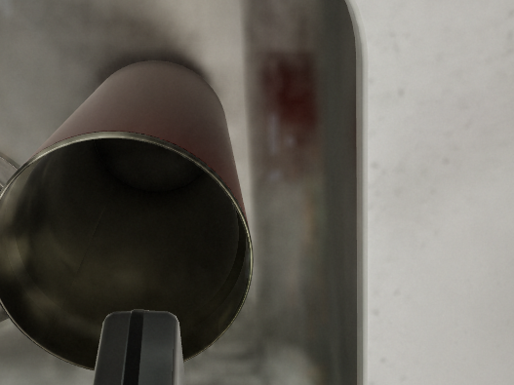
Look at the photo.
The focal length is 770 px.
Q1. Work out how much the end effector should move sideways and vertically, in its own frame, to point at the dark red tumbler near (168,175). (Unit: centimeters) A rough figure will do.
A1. left: 1 centimetre; down: 12 centimetres

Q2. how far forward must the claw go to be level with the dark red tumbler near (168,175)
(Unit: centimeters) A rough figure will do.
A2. 24 centimetres

